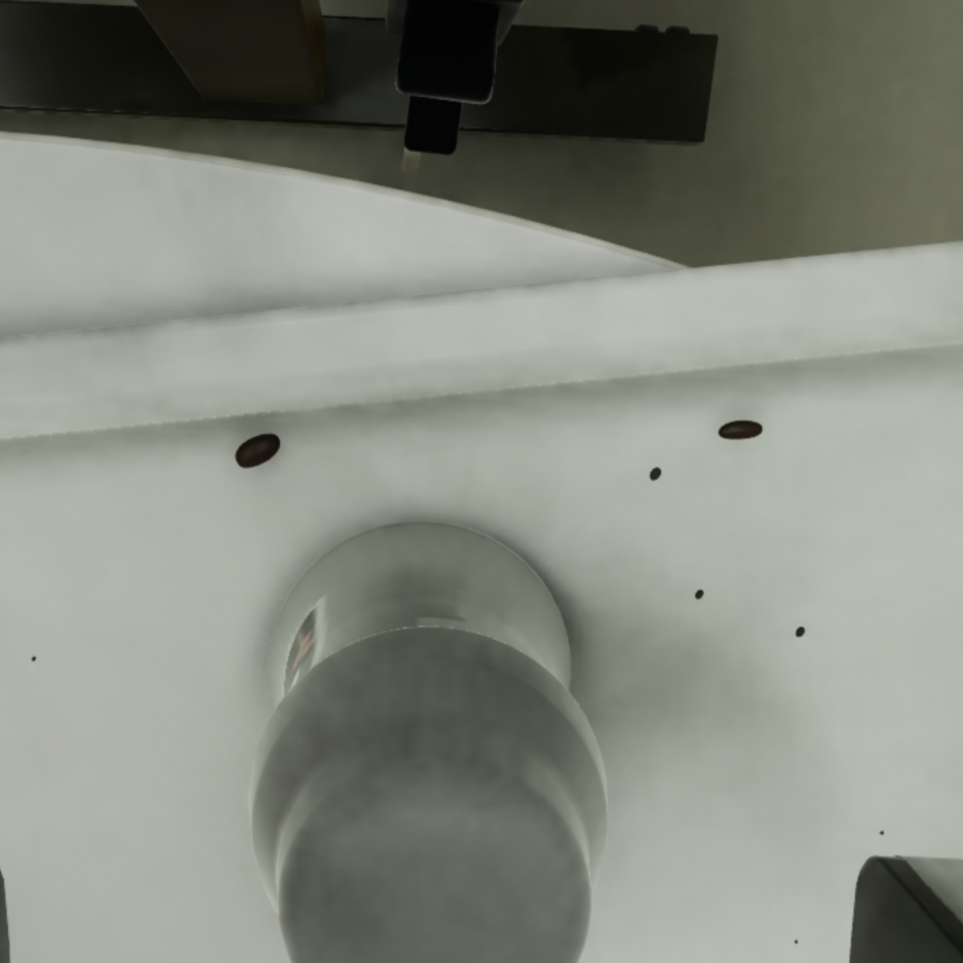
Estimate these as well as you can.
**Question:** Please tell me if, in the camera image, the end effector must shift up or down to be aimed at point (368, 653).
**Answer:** up

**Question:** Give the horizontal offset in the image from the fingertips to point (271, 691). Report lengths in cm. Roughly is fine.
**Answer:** 2 centimeters to the left

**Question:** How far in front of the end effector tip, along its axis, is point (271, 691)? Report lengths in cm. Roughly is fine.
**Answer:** 8 centimeters

